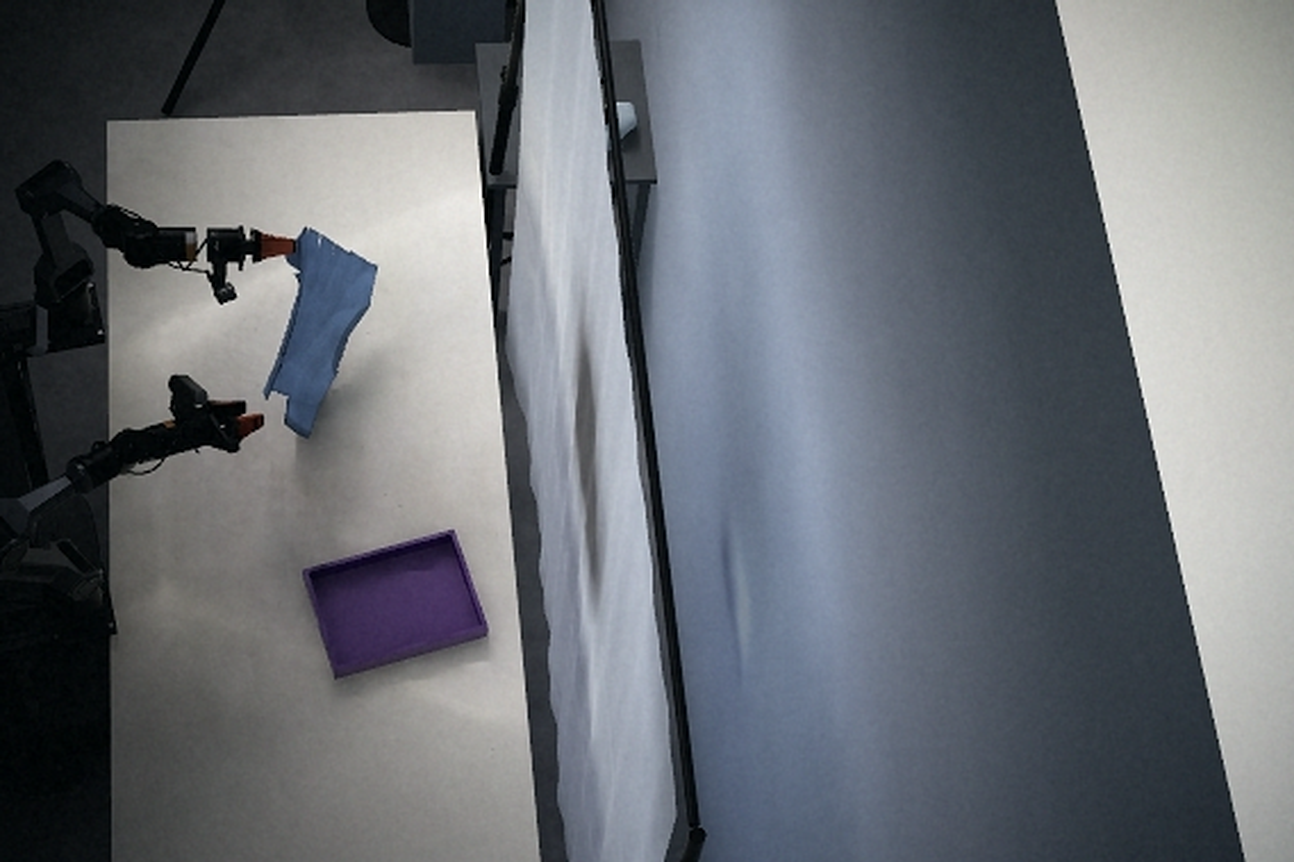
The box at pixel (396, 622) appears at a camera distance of 447 cm.
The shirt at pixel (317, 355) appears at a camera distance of 458 cm.
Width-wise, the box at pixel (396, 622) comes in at 28 cm.
